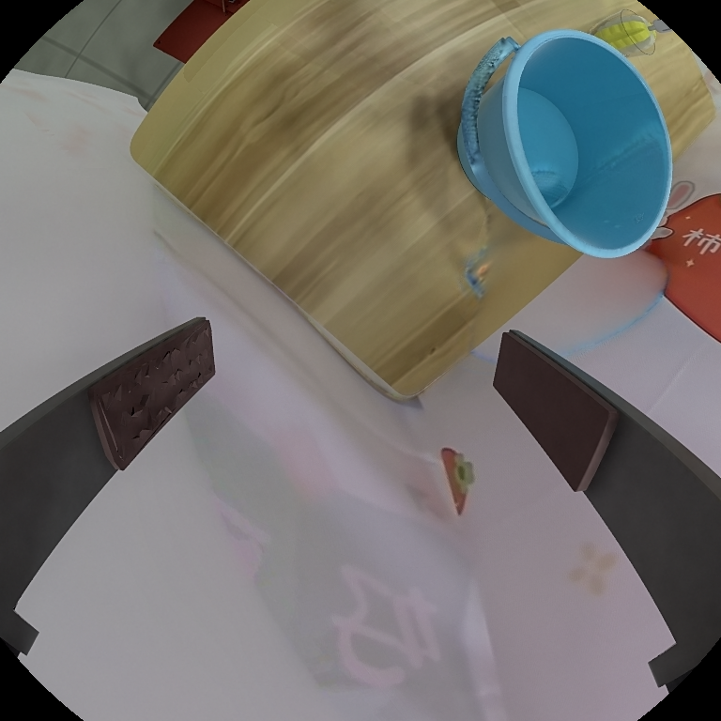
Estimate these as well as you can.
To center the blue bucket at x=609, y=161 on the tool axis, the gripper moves 28cm to the right and 16cm up.
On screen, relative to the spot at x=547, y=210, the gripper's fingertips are lower.
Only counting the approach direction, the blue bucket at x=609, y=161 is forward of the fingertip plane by 20cm.
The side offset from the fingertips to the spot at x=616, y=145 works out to 28cm to the right.
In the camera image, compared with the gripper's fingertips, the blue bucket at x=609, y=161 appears higher.
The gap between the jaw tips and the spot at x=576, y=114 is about 39cm.
